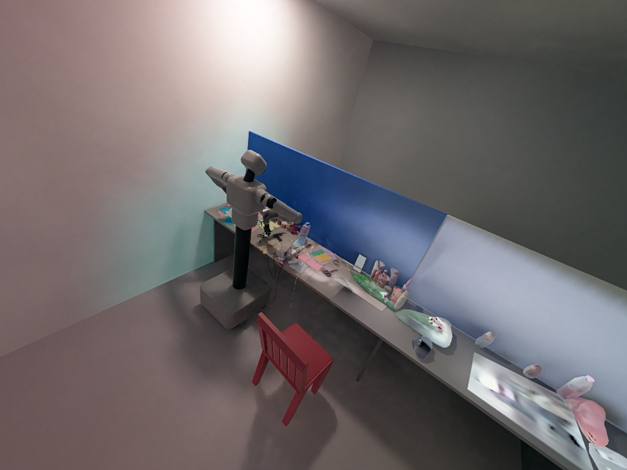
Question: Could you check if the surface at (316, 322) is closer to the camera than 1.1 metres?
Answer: no

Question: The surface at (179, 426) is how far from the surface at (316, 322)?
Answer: approx. 1.33 metres

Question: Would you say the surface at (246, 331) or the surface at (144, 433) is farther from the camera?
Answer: the surface at (246, 331)

